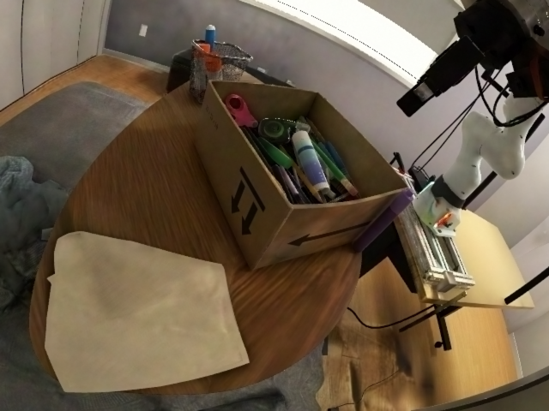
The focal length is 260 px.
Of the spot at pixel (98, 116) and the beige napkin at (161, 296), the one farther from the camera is the spot at pixel (98, 116).
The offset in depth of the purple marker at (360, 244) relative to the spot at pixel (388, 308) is -1.199 m.
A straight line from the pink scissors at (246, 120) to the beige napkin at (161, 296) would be 0.270 m long.
